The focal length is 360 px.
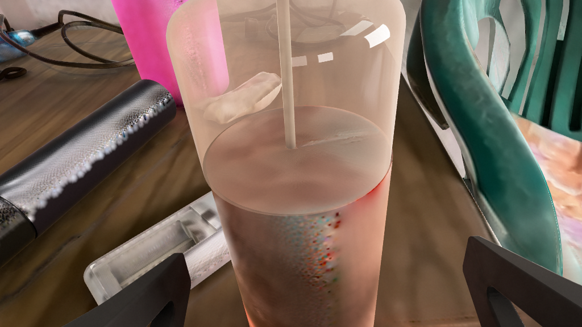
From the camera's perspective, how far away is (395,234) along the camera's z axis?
0.19 meters

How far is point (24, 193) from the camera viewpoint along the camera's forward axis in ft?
0.61

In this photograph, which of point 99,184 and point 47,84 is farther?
point 47,84

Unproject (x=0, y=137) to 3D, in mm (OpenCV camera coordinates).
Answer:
(-247, -22, 303)

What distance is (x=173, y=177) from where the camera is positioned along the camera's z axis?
239 mm

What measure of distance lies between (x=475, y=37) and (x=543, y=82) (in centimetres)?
17.9

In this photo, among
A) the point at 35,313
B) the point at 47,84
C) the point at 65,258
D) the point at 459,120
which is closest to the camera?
the point at 35,313

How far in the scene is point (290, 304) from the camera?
9.4cm

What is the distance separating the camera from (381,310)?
0.15 m

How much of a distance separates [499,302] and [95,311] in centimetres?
10.2

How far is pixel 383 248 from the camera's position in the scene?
17.9 cm

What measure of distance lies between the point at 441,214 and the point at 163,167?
182mm

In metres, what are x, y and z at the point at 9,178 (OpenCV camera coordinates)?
(-0.148, 0.008, 0.188)

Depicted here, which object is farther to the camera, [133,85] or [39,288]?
[133,85]

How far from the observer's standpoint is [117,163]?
0.24 metres

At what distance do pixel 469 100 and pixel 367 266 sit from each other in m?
0.22

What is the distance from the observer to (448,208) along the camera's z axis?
0.20 m
